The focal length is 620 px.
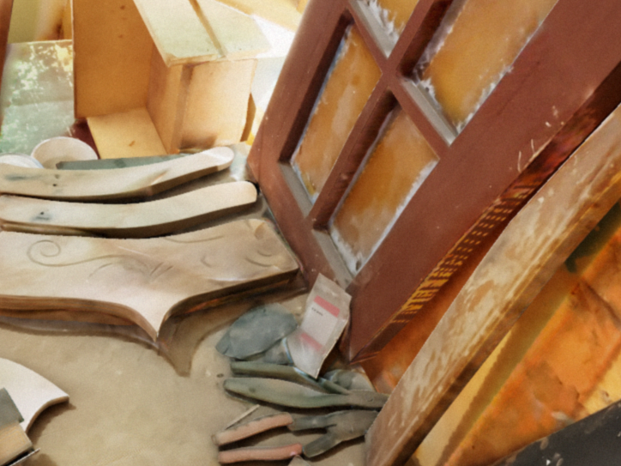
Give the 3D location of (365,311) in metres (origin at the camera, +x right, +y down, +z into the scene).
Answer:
(0.066, 0.095, 0.742)

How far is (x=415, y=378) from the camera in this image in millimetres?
643

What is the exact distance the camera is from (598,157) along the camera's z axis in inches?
17.82

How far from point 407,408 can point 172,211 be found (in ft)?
1.335

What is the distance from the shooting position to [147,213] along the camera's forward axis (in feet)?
2.696

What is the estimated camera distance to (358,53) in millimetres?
700

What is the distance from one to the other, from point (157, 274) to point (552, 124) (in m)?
0.486

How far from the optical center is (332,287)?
786mm

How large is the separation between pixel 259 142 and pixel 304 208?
14.0cm

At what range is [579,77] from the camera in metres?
0.462

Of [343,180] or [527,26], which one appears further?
[343,180]

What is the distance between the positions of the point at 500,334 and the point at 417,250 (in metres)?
0.140

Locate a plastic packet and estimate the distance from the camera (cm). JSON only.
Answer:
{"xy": [316, 342], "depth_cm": 77.8}

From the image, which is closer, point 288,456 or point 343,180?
point 288,456

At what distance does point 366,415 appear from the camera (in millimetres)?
752

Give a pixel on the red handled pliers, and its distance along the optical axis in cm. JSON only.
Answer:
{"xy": [337, 421], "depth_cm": 73.9}

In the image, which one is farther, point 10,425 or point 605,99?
point 10,425

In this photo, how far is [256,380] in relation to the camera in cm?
74.9

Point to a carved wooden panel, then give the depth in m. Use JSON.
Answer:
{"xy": [153, 275], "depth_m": 0.758}

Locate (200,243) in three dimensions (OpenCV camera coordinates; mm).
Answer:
(-145, 14, 814)
